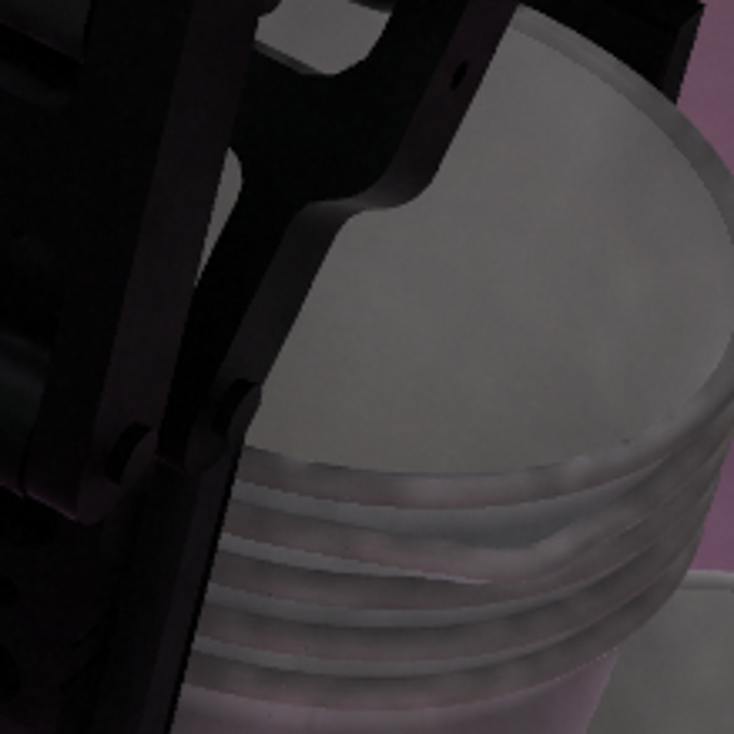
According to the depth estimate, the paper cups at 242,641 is 52.1 centimeters from the camera.
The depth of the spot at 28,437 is 47.5 centimeters.
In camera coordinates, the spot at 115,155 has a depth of 45.8 centimeters.
